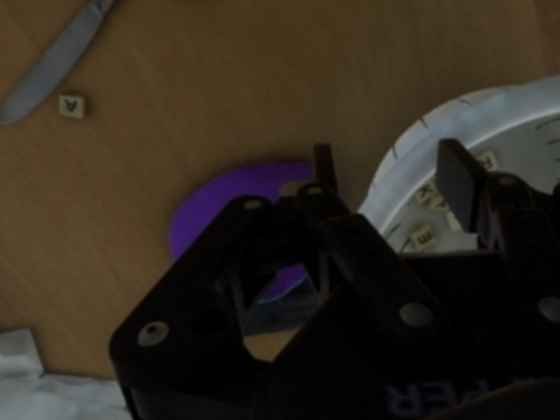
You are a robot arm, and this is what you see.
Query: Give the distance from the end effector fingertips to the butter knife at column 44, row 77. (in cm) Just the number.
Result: 30.5
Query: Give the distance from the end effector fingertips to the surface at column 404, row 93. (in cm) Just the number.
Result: 19.5
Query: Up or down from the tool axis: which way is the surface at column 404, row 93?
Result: down
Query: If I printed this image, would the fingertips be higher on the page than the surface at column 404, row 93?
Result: no
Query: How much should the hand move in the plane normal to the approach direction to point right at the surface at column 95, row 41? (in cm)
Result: 19.4 left / 2.0 up
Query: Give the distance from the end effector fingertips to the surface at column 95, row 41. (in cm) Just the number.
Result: 27.4
